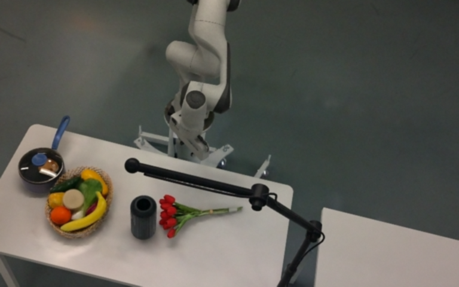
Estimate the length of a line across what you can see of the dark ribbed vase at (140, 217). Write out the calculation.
Physical span: about 9.7 cm
Opposite edges: (130, 217), (156, 217)
Span in the image = 156 - 130 = 26 px
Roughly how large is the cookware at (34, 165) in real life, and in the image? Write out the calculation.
Physical span: about 17.4 cm
Opposite edges: (17, 165), (63, 165)
Span in the image = 63 - 17 = 46 px
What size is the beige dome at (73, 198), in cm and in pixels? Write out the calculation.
Physical span: about 8.4 cm
Opposite edges: (73, 188), (73, 209)
Span in the image = 209 - 188 = 21 px
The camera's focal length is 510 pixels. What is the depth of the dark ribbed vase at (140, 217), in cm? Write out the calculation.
Depth = focal length * physical span / span in the image = 510 * 9.7 / 26 = 190.3 cm
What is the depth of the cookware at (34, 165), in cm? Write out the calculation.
Depth = focal length * physical span / span in the image = 510 * 17.4 / 46 = 192.9 cm
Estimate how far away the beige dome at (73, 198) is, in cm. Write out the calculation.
Depth = focal length * physical span / span in the image = 510 * 8.4 / 21 = 204.0 cm
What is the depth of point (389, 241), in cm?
217.3
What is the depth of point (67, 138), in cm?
226.3
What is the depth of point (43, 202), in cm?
206.4
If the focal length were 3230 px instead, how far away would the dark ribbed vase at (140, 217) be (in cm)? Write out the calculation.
Depth = focal length * physical span / span in the image = 3230 * 9.7 / 26 = 1205.0 cm
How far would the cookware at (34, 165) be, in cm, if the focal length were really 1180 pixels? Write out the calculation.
Depth = focal length * physical span / span in the image = 1180 * 17.4 / 46 = 446.3 cm
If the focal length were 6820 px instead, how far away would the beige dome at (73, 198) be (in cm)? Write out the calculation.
Depth = focal length * physical span / span in the image = 6820 * 8.4 / 21 = 2728.0 cm
